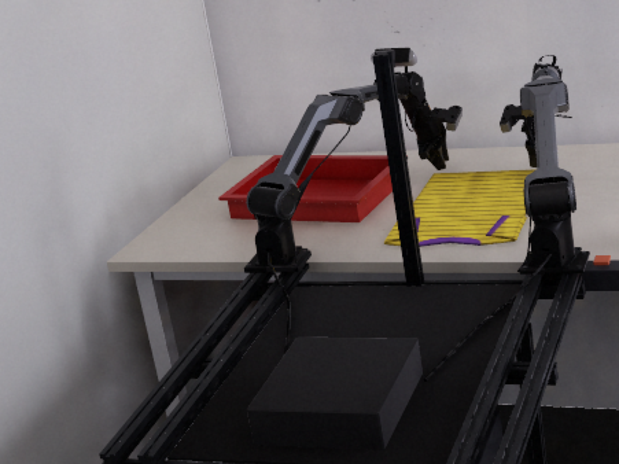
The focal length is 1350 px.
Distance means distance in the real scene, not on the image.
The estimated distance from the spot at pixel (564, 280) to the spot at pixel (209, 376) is 2 feet.
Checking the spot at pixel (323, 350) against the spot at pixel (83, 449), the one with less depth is the spot at pixel (323, 350).
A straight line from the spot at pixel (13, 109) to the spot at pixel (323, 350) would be 3 feet long.
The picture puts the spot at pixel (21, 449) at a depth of 9 feet.
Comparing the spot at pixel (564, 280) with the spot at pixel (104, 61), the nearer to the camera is the spot at pixel (564, 280).
